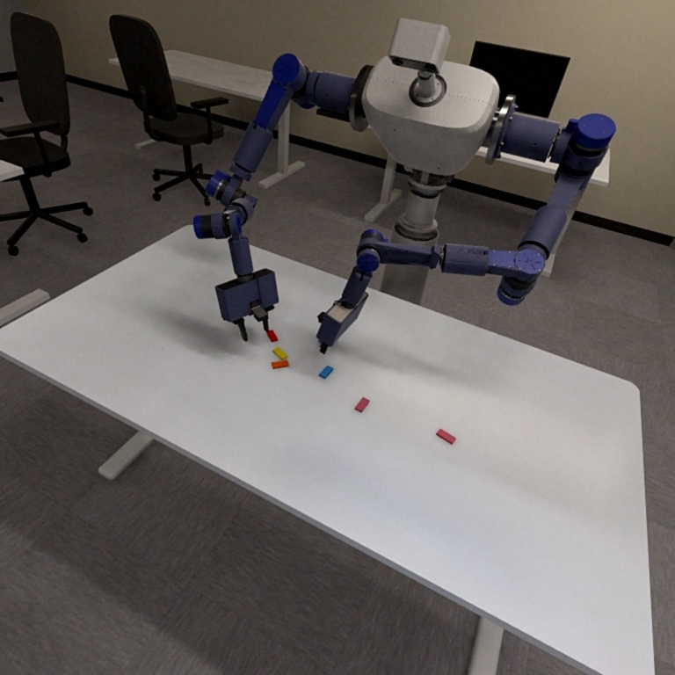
From this vantage point, how far off is the surface at (628, 460) (cm)?
Roughly 107.3 cm.
Can you tell how far the surface at (429, 525) is from the camera (cm)?
Roughly 89.9 cm.
What's the depth to the surface at (453, 453) (cm)?
Roughly 103.8 cm.
If you stretched a string from the surface at (507, 540) straight to the surface at (628, 460), how long would it be (cm)?
Roughly 41.4 cm.
which one is more distant the surface at (159, 274) or the surface at (589, 620)
The surface at (159, 274).
I want to know how far the surface at (429, 525) is from the surface at (453, 95). (Unit: cm)
Roughly 98.4 cm.
